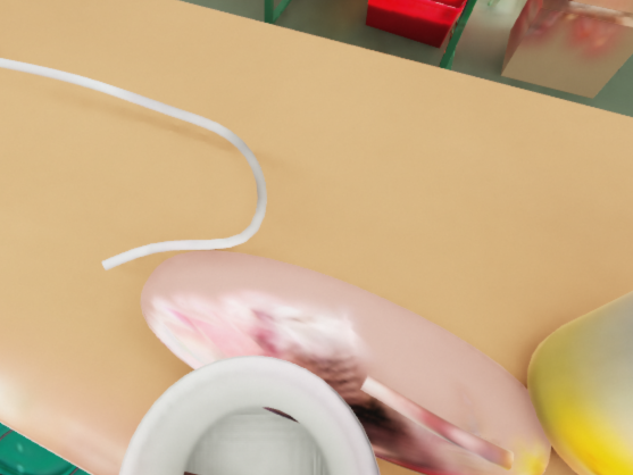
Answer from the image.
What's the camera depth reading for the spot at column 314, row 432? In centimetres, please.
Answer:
13.7 cm
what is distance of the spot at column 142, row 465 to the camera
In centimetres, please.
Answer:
8.7 cm
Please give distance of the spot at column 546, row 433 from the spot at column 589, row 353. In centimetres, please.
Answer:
4.0 cm
